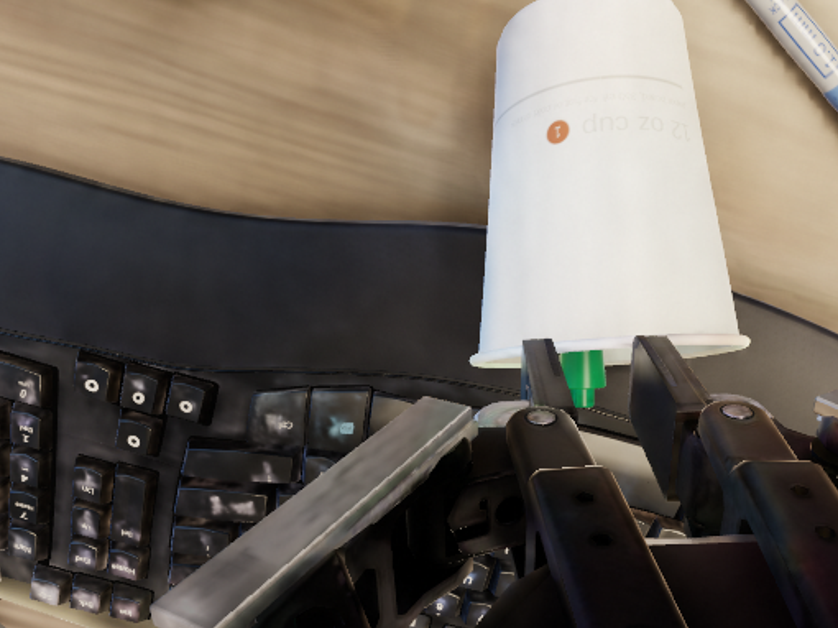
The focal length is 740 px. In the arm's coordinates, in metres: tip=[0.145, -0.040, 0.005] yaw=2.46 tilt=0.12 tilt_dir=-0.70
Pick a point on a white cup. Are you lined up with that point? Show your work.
White cup: pixel (584, 275)
Spot straight below the gripper: (583, 315)
Gap right in the picture ≈ 0.000 m
Gap up in the picture ≈ 0.009 m
Picture right, in the arm's axes = (cos(yaw), sin(yaw)) = (cos(2.46), sin(2.46)) = (-0.777, 0.630)
Picture up, in the arm's axes = (-sin(yaw), cos(yaw)) = (-0.630, -0.777)
Move = gap right * picture right + gap up * picture up = 0.000 * (-0.777, 0.630) + 0.009 * (-0.630, -0.777) = (-0.006, -0.007) m
New position = tip + move = (0.145, -0.040) + (-0.006, -0.007) = (0.139, -0.047) m
Distance to move = sqrt((-0.006)^2 + (-0.007)^2) = 0.009 m
Lined up (within 0.02 m)? 0.009 < 0.02, so yes
